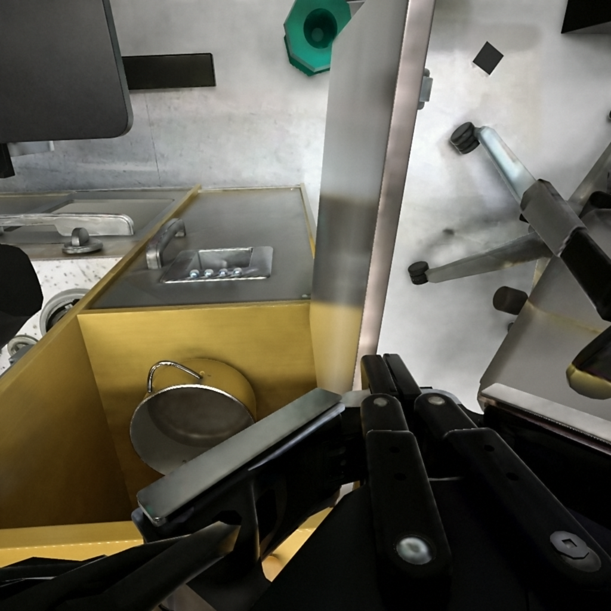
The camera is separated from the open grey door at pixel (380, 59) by six inches.
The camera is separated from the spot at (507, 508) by three inches.
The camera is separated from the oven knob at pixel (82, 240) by twenty-five inches.
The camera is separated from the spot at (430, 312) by fifty-one inches.
